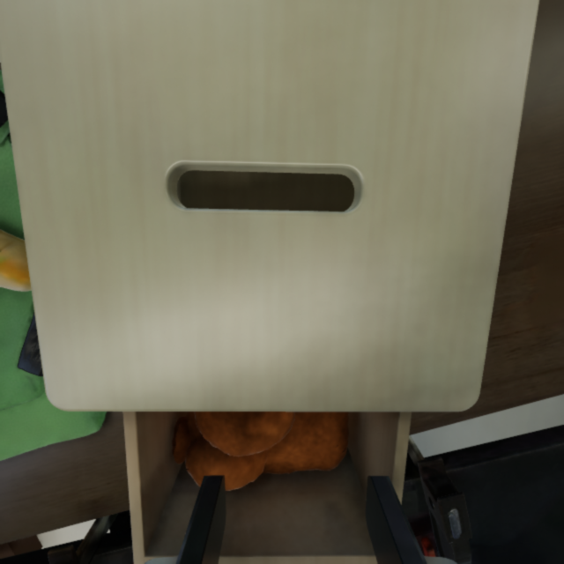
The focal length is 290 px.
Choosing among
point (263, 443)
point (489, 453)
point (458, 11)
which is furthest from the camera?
point (489, 453)

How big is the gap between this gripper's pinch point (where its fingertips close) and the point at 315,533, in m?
0.04

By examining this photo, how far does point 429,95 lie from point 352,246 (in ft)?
0.15

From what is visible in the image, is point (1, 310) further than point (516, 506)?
No

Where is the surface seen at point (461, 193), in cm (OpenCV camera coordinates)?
(5.4, -2.7, 8.9)

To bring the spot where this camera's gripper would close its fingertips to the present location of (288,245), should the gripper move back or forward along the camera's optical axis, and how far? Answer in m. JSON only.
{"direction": "back", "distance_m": 0.027}

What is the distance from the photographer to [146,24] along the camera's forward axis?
0.258 feet

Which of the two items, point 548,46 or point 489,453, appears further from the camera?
point 489,453

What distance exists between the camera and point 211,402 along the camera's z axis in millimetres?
99

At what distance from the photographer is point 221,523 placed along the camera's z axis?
106 mm

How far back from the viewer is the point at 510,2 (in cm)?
8.0

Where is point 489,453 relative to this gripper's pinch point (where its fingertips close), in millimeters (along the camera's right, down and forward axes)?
(158, 52, 114)

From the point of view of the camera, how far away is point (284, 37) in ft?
0.26

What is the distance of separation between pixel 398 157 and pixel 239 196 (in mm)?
116

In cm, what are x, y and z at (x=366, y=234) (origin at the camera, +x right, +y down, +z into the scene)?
(2.6, -1.4, 9.0)

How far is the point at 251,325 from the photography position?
3.72 inches

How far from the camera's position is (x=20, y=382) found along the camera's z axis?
0.21m

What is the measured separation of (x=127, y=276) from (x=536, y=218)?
0.25 m

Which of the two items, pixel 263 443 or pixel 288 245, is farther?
pixel 263 443

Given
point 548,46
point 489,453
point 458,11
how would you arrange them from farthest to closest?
point 489,453
point 548,46
point 458,11

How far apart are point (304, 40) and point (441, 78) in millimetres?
40

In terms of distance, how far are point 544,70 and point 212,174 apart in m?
0.22

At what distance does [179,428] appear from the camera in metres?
0.15

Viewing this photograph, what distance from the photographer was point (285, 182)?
0.18 metres

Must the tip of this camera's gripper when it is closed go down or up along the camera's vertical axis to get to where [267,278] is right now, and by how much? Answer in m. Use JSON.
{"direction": "up", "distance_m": 0.083}

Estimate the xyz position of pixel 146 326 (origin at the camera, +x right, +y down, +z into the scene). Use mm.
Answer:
(-43, 14, 94)
